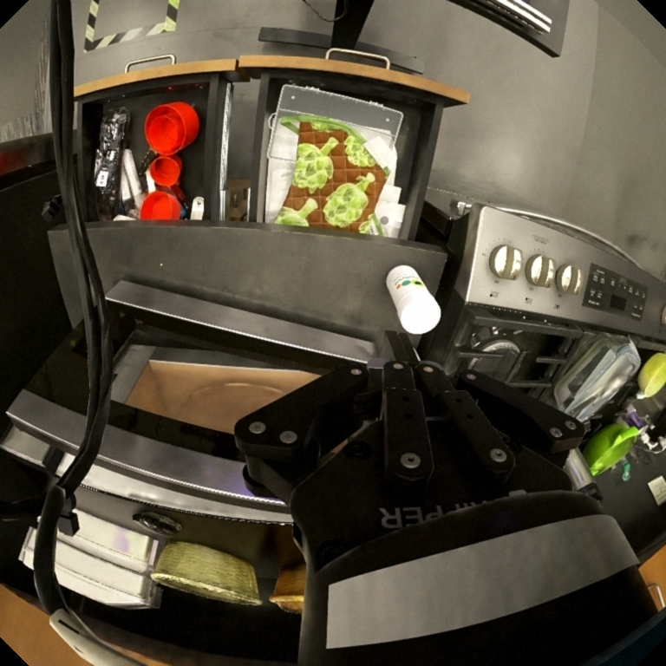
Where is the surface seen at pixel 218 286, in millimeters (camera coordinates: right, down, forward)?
(-179, -73, 463)

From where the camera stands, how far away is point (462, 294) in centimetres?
41.5

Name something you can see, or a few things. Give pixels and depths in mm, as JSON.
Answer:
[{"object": "stove", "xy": [470, 318], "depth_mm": 408}, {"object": "white box", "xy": [123, 589], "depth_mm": 255}]

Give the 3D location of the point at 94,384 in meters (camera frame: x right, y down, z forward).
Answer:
(-0.093, 0.020, 0.095)

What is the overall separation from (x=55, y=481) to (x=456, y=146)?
1526 millimetres

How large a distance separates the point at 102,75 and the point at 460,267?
1585mm

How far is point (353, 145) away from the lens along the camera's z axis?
40.4cm

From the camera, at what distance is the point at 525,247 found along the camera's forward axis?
1.261 ft

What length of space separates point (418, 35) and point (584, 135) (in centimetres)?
93.6

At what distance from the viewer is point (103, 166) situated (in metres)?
0.400

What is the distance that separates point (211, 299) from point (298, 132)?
299mm

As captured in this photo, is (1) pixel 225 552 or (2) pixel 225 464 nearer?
(2) pixel 225 464

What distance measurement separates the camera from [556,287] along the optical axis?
40.8 cm

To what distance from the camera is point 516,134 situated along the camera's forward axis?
0.993 metres

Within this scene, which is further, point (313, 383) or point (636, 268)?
point (636, 268)

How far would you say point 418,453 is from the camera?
7.3 cm

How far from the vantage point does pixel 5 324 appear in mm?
298

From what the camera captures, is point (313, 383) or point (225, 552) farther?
point (225, 552)
